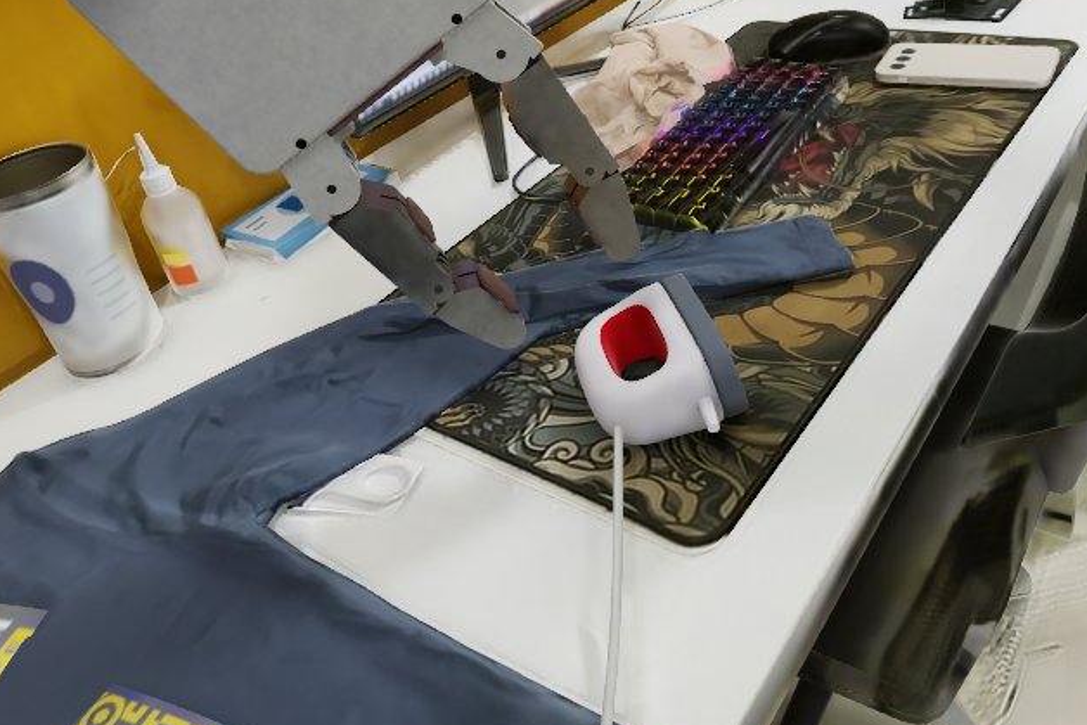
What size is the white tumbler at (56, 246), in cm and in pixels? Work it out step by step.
Actual size ≈ 18.2 cm
Edges: (15, 154), (112, 373)
Size in pixels = sqrt((112 - 15)^2 + (373 - 154)^2) = 240 px
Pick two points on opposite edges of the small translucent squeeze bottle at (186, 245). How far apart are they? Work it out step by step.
Actual size ≈ 9.0 cm
Edges: (163, 195), (208, 290)
Size in pixels = sqrt((208 - 163)^2 + (290 - 195)^2) = 105 px
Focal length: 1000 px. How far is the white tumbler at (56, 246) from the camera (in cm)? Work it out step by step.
Depth = focal length * actual size / size in pixels = 1000 * 18.2 / 240 = 75.8 cm
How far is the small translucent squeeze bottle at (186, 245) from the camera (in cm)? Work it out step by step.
Depth = focal length * actual size / size in pixels = 1000 * 9.0 / 105 = 85.7 cm
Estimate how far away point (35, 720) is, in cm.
49.8
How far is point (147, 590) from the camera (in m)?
0.56
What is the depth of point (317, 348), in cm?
73.5
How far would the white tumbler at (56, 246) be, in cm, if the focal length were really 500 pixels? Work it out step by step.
Depth = focal length * actual size / size in pixels = 500 * 18.2 / 240 = 37.9 cm
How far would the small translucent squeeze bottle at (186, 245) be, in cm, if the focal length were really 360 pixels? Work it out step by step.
Depth = focal length * actual size / size in pixels = 360 * 9.0 / 105 = 30.9 cm
